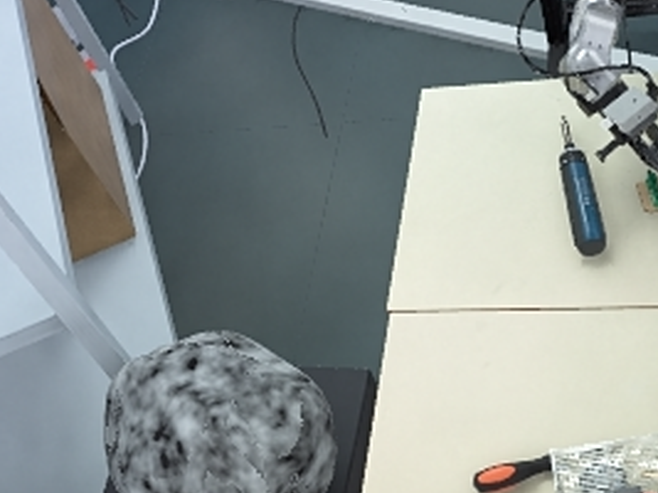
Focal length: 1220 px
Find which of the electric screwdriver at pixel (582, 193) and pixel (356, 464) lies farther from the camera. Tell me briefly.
I'd go with pixel (356, 464).
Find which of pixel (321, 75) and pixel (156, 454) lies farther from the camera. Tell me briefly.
I'd go with pixel (321, 75).
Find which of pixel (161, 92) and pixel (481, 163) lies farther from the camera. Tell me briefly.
I'd go with pixel (161, 92).
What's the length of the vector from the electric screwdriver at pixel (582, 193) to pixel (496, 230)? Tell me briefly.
Best guess: 0.13 m.
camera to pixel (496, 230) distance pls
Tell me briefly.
Depth: 1.65 m.
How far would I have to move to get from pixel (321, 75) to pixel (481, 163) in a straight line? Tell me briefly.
Estimated: 1.39 m.
